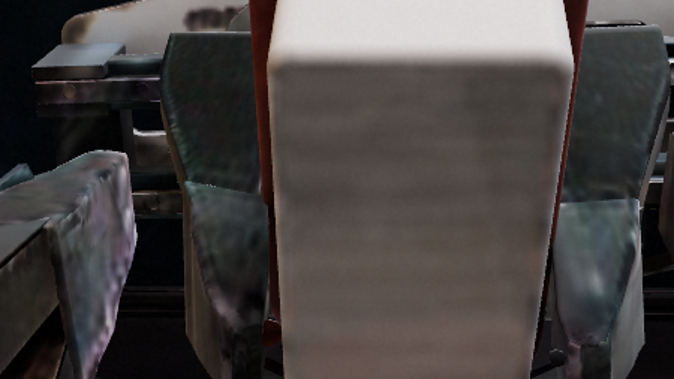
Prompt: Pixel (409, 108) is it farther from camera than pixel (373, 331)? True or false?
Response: false

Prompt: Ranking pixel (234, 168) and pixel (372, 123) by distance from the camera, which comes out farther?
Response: pixel (234, 168)

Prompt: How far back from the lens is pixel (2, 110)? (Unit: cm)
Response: 90.1 cm

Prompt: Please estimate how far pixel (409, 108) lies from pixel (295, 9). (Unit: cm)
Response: 1.6 cm

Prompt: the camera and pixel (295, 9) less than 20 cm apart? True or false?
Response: true

